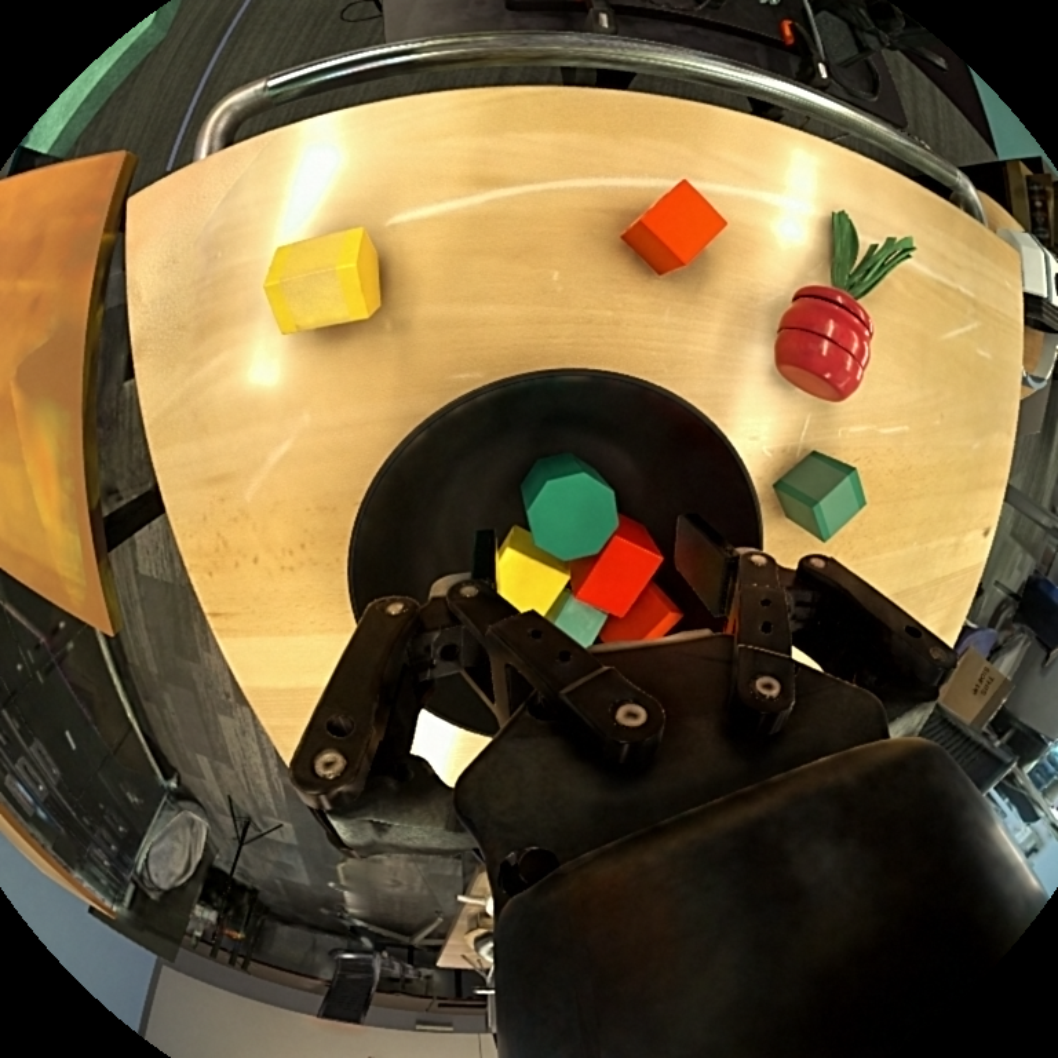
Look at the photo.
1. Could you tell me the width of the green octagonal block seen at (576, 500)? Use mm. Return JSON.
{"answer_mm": 36}
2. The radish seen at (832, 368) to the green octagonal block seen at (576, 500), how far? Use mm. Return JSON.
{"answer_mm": 135}
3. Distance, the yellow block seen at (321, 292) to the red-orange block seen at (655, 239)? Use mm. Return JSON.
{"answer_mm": 136}
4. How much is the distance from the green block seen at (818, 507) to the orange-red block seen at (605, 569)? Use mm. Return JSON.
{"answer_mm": 120}
